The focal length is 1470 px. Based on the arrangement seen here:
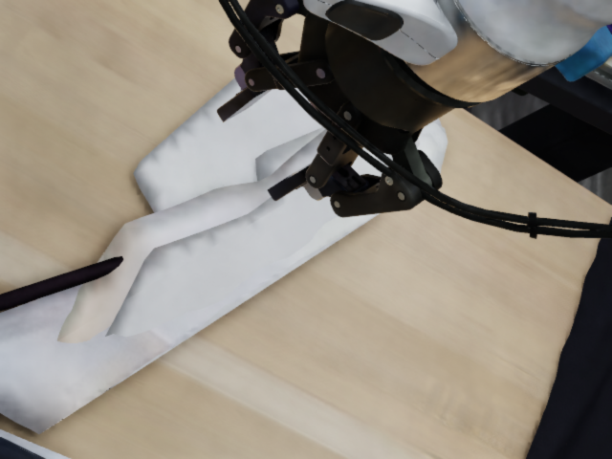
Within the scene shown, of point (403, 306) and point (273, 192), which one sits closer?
point (273, 192)

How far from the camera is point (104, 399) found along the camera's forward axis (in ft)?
2.790

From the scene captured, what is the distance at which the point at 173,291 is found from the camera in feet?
2.891

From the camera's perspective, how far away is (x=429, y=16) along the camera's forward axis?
626 millimetres

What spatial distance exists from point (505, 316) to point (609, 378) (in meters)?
0.097

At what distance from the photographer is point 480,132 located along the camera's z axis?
106.6 cm

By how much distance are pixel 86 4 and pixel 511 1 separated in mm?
385

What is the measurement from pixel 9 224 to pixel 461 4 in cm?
34.3

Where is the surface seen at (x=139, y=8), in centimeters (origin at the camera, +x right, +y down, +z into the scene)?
(-10.7, -14.2, 93.9)

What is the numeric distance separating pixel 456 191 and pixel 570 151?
1.640 feet

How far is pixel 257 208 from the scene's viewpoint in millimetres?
930

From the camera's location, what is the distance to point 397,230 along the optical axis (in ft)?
3.279

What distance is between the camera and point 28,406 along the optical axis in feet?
2.677

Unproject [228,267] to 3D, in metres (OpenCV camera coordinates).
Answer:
(-0.048, 0.023, 0.907)

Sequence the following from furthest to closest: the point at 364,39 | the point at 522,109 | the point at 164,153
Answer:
the point at 522,109 → the point at 164,153 → the point at 364,39

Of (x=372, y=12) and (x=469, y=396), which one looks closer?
(x=372, y=12)

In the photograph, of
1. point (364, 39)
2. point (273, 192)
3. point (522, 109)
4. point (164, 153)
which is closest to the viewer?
point (364, 39)

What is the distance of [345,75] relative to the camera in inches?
27.32

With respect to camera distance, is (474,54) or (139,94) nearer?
(474,54)

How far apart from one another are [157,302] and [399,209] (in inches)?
7.64

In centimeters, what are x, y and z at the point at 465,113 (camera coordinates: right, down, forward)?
(11.6, -8.4, 106.5)

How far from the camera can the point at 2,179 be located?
855 mm

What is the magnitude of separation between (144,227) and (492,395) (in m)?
0.278
